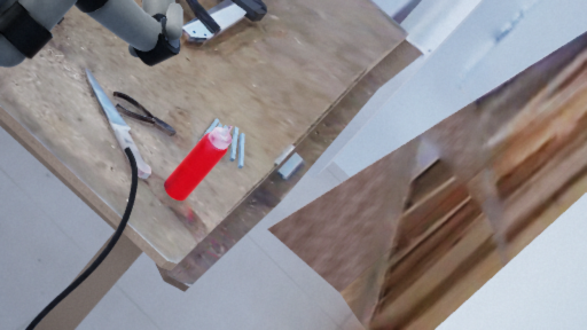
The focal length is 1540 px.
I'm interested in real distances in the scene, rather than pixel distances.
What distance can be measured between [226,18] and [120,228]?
0.844 m

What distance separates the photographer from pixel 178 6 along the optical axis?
3012 mm

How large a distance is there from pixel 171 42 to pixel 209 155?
26.3 cm

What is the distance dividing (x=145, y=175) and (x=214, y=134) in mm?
184

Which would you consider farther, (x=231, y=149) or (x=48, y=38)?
(x=231, y=149)

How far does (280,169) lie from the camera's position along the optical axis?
350.4cm

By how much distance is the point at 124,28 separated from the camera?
9.370ft

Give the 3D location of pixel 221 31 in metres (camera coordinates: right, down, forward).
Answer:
(-0.172, -0.320, 3.681)

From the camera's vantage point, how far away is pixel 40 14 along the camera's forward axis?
273.7 centimetres

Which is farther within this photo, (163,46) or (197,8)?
(197,8)

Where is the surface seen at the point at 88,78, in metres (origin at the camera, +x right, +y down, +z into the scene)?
(-0.433, -0.183, 3.251)

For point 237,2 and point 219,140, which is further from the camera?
point 237,2

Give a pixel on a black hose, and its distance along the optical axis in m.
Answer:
(46, 309), 3.033 m

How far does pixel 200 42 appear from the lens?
3.582 m

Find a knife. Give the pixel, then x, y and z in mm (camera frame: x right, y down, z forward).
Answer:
[118, 124], at (-365, -85, 3208)

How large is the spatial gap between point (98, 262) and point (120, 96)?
434 mm

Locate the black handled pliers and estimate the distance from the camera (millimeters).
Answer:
(158,123), 3288 millimeters

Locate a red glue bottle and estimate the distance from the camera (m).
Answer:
(196, 167), 3.109 m

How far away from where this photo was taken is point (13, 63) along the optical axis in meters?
2.759

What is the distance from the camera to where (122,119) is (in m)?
3.225

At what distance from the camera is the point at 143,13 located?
9.482 feet
